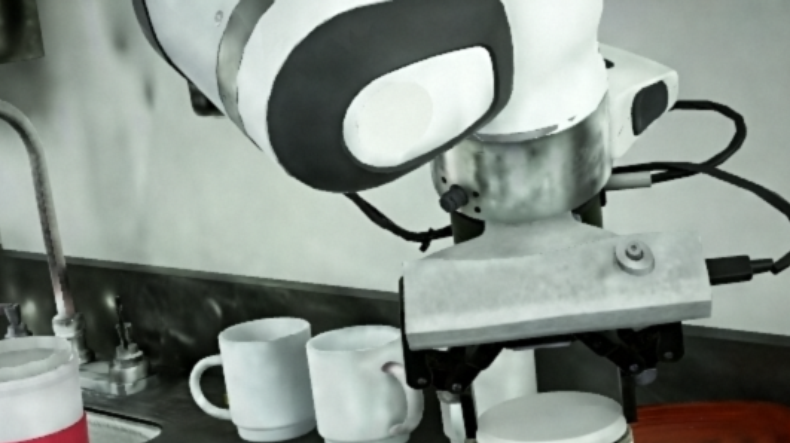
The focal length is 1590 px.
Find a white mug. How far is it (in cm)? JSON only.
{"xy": [281, 382], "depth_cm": 132.2}
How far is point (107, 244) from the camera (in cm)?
169.3
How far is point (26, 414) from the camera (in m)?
1.014
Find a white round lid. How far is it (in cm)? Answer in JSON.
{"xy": [577, 419], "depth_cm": 86.2}
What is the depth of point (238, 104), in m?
0.665
